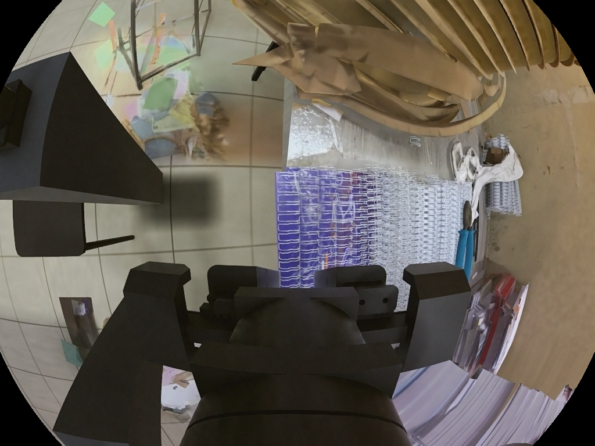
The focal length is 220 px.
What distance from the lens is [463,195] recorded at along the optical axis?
0.301 metres

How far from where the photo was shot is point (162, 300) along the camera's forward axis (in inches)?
3.34

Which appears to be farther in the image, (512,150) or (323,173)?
(512,150)

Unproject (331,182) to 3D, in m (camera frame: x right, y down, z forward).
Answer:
(0.034, -0.040, 0.218)

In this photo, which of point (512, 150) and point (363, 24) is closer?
point (363, 24)

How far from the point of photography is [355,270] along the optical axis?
0.115 m

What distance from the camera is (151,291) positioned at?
0.283 feet

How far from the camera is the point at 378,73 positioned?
22.4cm

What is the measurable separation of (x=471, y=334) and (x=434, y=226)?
13.26 inches

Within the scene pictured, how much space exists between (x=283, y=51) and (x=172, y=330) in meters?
0.202

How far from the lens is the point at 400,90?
0.261 meters

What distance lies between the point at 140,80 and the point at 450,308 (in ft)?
4.248

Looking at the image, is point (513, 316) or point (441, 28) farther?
point (513, 316)

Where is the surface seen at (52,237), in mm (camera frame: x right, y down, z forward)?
(-653, 38, 335)

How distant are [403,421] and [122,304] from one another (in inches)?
30.59

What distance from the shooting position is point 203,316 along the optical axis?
104 millimetres

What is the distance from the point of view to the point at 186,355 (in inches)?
3.45
